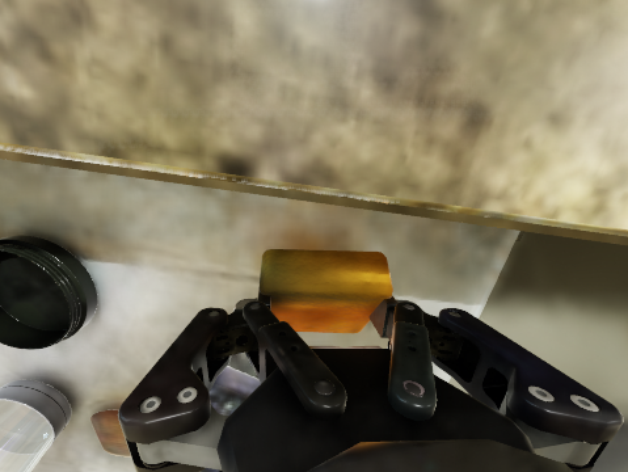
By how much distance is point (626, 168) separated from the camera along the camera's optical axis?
0.060 meters

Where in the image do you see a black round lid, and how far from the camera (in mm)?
(19, 312), 187 mm

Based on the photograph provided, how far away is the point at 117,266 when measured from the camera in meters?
0.196

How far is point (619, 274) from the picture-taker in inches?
6.65

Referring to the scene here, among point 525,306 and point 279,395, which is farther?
point 525,306

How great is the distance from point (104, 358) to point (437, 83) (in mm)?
324

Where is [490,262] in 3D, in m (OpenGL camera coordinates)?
(0.149, -0.027, -0.243)

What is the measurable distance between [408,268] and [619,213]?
0.177m

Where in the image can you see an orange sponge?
[352,296]

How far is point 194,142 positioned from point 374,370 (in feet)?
0.281

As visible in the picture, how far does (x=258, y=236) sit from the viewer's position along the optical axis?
208 millimetres

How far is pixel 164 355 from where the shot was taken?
0.078 meters

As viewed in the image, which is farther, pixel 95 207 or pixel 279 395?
pixel 95 207

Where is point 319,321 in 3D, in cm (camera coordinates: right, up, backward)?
(0.1, -5.9, -16.6)

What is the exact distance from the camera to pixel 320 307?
0.479 feet

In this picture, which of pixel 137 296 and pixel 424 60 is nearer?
pixel 424 60

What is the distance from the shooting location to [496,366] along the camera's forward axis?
0.326 feet

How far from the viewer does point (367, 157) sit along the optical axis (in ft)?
0.170

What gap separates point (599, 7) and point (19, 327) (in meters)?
0.359
